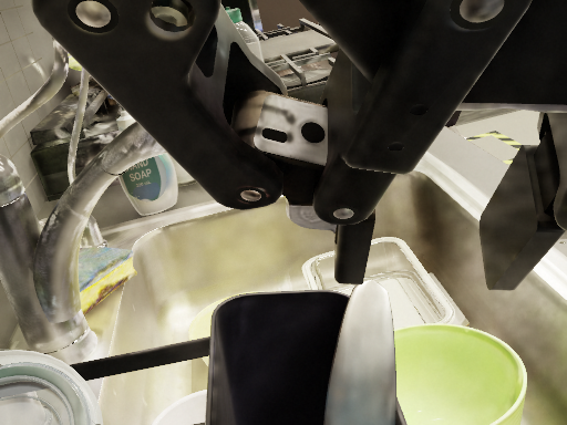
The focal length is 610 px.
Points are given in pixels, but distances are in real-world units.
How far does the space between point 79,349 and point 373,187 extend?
463 millimetres

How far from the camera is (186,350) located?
10.88 inches

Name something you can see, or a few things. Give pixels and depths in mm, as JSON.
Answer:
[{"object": "tap spout", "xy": [117, 155], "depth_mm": 410}, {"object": "tap handle", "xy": [59, 60], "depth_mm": 445}]

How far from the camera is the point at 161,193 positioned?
79.6 cm

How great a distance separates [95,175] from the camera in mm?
423

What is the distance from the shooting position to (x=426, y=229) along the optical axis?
77.6 cm

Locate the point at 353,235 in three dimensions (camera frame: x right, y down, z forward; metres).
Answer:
(0.015, 0.005, 0.134)

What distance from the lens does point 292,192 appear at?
0.125 meters

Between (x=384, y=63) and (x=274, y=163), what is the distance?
0.036 meters

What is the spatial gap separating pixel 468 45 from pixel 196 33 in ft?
0.114

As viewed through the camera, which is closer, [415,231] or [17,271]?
[17,271]

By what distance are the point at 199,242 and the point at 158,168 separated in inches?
4.36

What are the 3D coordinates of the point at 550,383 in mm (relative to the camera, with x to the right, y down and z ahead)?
(228, 146, 517)

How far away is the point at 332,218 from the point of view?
121 mm

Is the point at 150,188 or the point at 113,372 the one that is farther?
the point at 150,188

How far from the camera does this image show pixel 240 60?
0.116 metres

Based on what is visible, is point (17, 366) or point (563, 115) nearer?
point (563, 115)

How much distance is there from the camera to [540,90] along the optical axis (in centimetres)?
9.0
